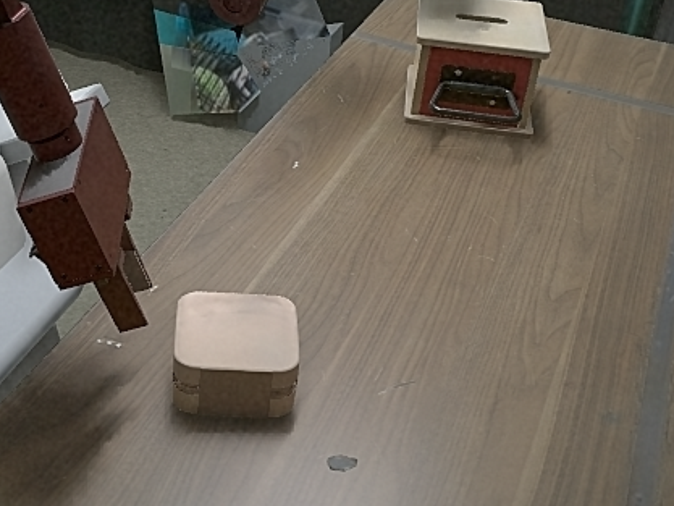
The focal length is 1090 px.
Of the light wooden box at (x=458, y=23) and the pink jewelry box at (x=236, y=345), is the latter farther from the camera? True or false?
False

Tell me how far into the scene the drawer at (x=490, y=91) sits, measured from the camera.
49.9 inches

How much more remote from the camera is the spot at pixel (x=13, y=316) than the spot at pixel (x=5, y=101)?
20.4 inches

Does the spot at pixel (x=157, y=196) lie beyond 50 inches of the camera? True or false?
True

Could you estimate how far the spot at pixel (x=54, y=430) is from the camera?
32.5 inches

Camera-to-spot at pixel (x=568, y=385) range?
37.1 inches

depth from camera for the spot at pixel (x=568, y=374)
37.6 inches

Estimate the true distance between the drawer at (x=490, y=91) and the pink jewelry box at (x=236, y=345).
21.6 inches

